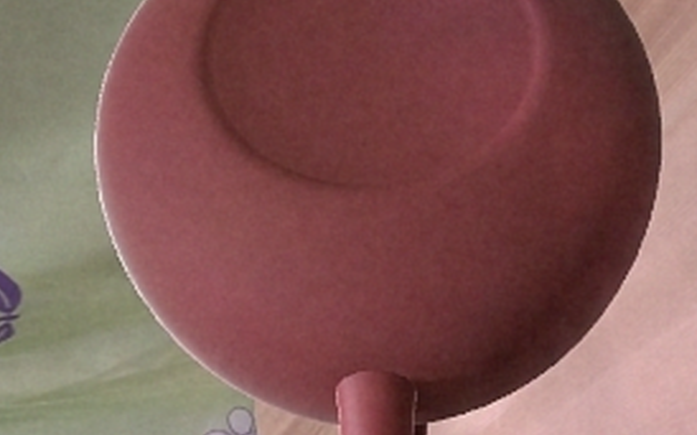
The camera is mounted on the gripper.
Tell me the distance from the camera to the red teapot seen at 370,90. Close to 4.1 in.
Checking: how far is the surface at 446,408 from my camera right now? Approximately 4.3 in.
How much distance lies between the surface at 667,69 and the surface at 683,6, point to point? I'd say 0.9 in.
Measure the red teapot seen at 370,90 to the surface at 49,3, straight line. Straight line: 10.4 in.
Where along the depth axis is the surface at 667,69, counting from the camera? Maybe 12.0 in.
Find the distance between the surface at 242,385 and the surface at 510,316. It comes to 1.5 in.
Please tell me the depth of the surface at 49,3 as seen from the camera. Close to 13.1 in.
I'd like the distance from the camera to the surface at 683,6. It's about 11.8 in away.
